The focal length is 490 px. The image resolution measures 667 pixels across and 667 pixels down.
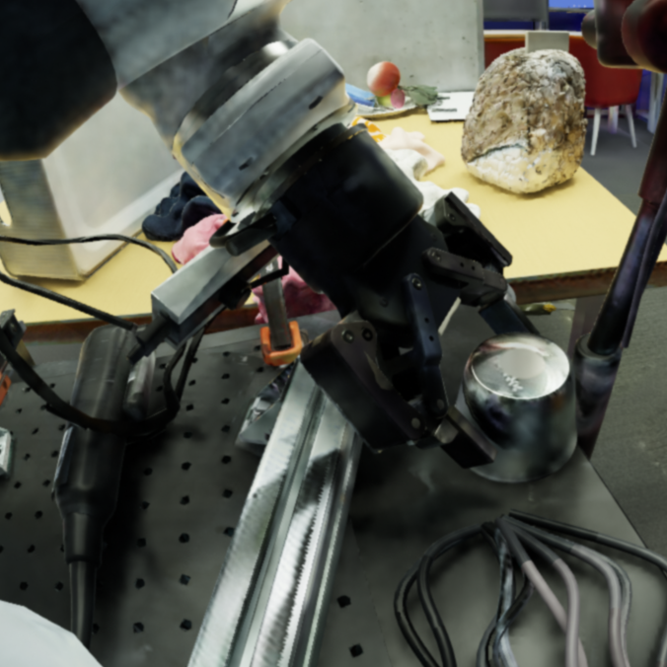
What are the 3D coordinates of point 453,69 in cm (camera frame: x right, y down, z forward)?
(30.5, -68.8, 113.1)

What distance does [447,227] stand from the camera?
0.27m

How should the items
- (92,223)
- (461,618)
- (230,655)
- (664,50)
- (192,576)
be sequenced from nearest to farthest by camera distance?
(664,50) < (230,655) < (461,618) < (192,576) < (92,223)

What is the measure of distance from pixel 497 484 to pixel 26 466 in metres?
0.30

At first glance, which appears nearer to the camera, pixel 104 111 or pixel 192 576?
pixel 192 576

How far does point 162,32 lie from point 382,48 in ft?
3.86

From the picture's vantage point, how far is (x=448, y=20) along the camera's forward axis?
1049mm

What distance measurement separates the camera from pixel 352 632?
19.3cm

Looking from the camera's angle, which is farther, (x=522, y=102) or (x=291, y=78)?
(x=522, y=102)

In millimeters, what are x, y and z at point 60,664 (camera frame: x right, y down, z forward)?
(-90, 108, 119)

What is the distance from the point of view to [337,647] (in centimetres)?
18.8

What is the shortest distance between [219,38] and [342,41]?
111.2 cm

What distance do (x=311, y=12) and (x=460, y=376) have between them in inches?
43.92

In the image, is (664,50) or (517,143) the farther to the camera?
(517,143)

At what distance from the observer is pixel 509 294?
11.27 inches

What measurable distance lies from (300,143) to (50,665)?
0.22 meters

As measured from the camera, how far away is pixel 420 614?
206 mm

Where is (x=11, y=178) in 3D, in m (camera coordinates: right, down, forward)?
(-0.411, -0.177, 0.509)

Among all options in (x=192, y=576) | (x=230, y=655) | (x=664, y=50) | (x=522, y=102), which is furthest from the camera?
(x=522, y=102)

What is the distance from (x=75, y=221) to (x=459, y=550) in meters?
0.56

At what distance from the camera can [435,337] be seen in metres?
0.22

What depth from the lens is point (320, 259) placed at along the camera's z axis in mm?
219

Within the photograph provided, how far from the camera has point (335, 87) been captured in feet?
0.52
